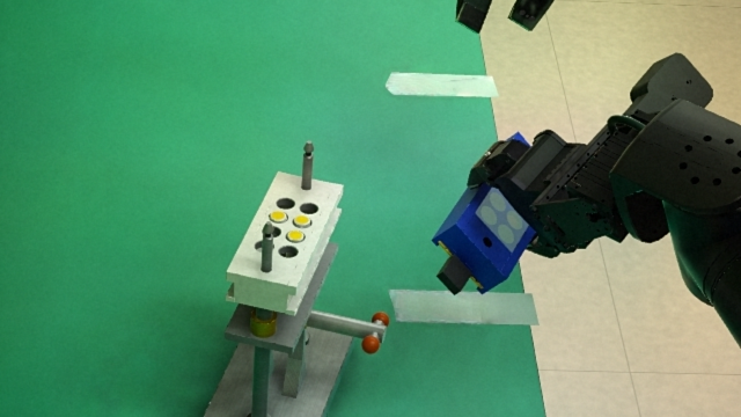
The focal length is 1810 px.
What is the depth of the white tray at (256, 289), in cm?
157.8
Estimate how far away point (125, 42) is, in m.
2.107
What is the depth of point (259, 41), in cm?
213.0
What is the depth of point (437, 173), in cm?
194.4
